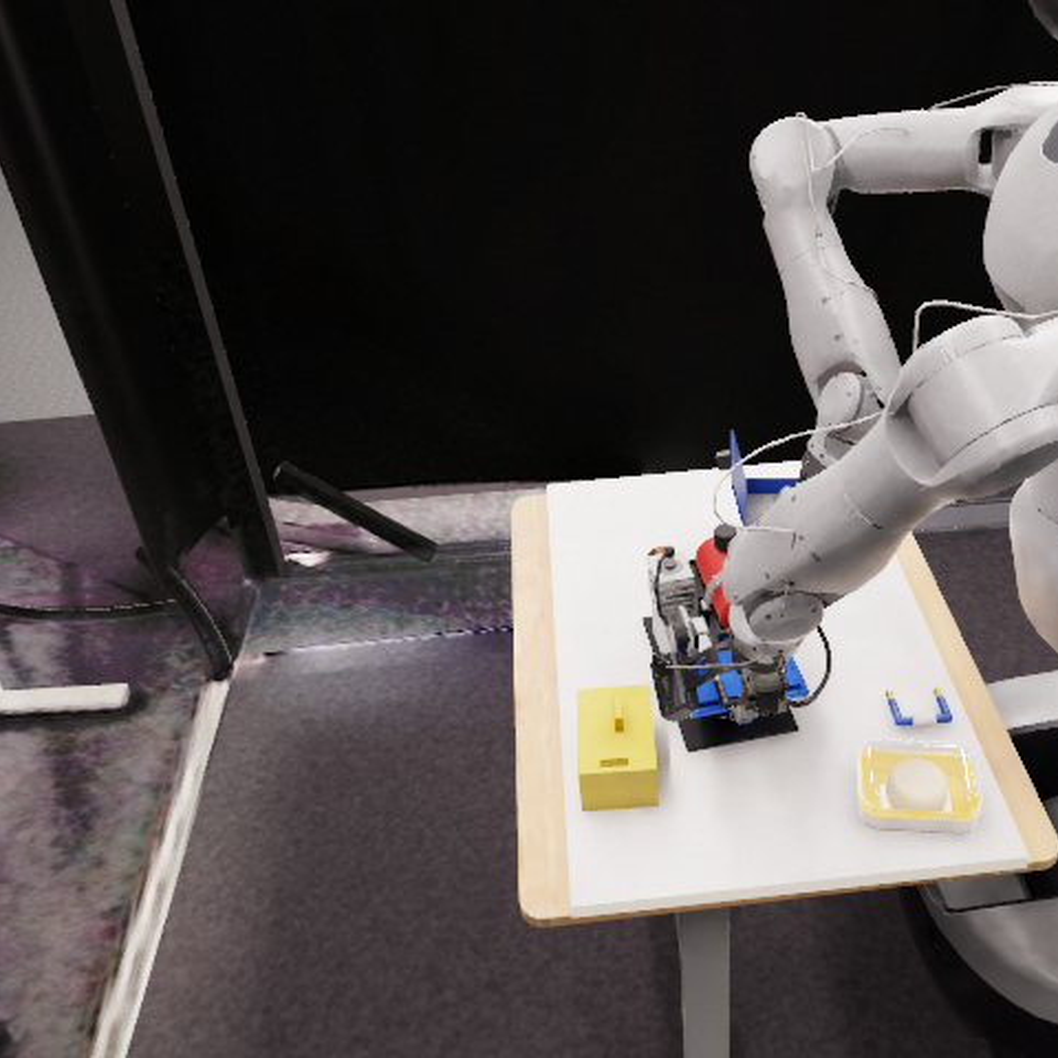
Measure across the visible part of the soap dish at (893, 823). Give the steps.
Real size ≈ 12.3 cm
Edge pixels: (860, 814), (974, 825)
Size in the image = √((974 - 860)² + (825 - 814)²) = 115 px
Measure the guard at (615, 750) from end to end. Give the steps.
Real size ≈ 14.6 cm
Edge pixels: (611, 687), (620, 808)
Size in the image = √((620 - 611)² + (808 - 687)²) = 121 px
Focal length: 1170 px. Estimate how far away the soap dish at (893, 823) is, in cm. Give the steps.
Distance from the camera = focal length · real size / size in the image = 1170 · 12.3 / 115 = 125.1 cm
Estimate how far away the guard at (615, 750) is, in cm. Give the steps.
Distance from the camera = focal length · real size / size in the image = 1170 · 14.6 / 121 = 141.2 cm
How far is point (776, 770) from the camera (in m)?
1.37
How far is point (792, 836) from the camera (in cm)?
129.5
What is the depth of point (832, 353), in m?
1.35
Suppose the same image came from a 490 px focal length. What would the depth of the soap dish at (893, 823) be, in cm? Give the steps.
Distance from the camera = focal length · real size / size in the image = 490 · 12.3 / 115 = 52.4 cm
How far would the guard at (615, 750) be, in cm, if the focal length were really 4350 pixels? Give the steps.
Distance from the camera = focal length · real size / size in the image = 4350 · 14.6 / 121 = 524.9 cm
